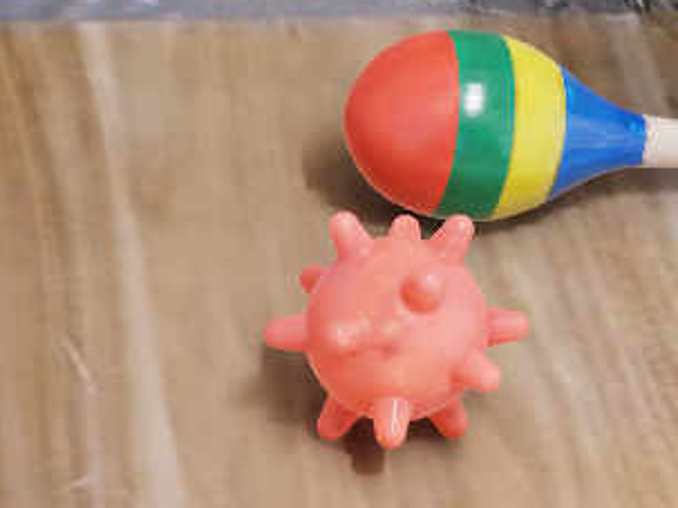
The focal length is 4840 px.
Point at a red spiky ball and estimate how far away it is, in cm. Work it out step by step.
Pixel: (385, 298)
Edge pixels: (330, 440), (466, 217)
Size in the image = sqrt((466 - 330)^2 + (440 - 217)^2) = 261 px
Actual size ≈ 7.3 cm
Distance = focal length * actual size / size in the image = 4840 * 7.3 / 261 = 135.4 cm
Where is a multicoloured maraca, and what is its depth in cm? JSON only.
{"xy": [506, 142], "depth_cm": 141.2}
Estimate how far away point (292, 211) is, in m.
1.442
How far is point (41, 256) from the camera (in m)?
1.411
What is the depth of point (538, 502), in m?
1.327
